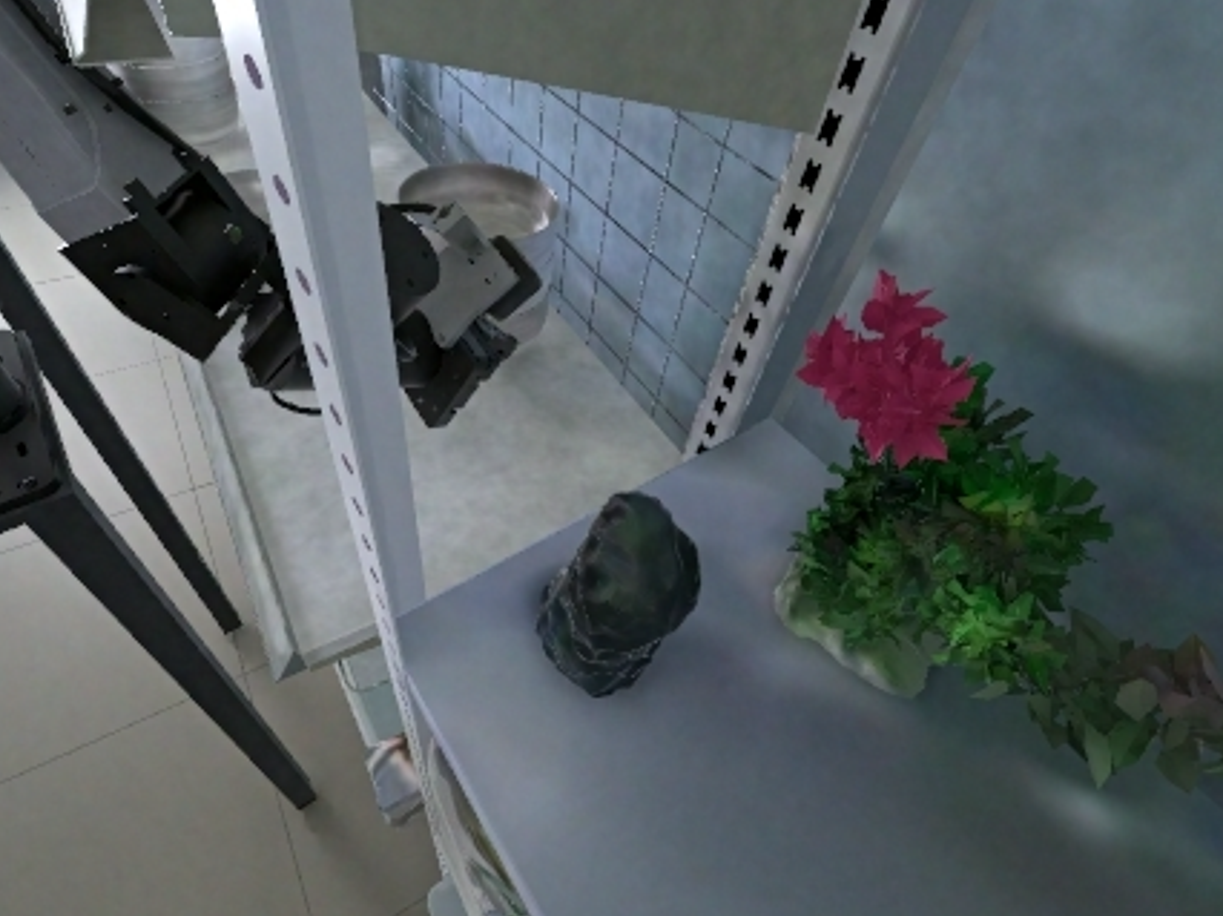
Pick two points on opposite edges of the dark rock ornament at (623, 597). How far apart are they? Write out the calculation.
Physical size ≈ 4.9 cm
Edges: (574, 560), (671, 633)
Size in the image = √((671 - 574)² + (633 - 560)²) = 121 px
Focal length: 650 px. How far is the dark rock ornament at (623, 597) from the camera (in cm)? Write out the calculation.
Distance from the camera = focal length · physical size / size in the image = 650 · 4.9 / 121 = 26.3 cm
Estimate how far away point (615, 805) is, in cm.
28.7
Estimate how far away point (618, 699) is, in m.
0.318
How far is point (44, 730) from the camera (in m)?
1.380
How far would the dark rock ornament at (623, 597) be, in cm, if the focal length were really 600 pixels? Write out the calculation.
Distance from the camera = focal length · physical size / size in the image = 600 · 4.9 / 121 = 24.3 cm
